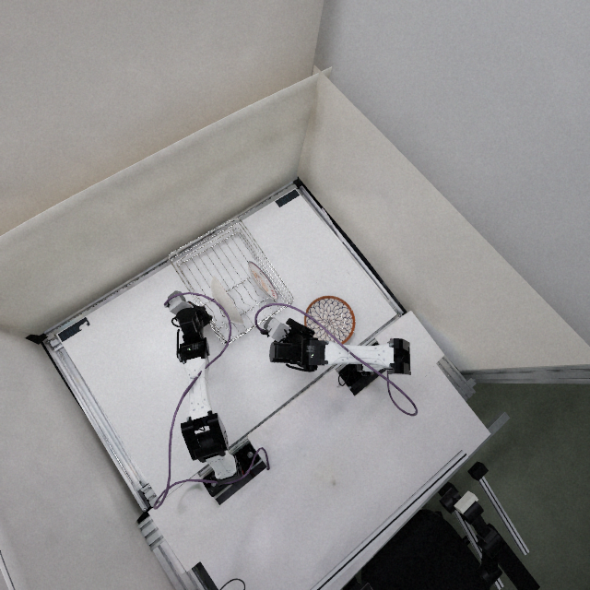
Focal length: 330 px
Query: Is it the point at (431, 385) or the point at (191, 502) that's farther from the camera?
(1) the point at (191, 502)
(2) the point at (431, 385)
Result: 2
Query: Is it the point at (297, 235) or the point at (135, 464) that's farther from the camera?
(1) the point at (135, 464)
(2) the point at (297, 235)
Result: 2
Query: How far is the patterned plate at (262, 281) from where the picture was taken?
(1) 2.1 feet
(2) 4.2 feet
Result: 2
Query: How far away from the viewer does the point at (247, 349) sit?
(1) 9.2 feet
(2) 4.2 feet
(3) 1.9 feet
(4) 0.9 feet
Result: 2
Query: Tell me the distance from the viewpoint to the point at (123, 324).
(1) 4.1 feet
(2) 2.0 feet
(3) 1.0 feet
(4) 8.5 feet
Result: 1
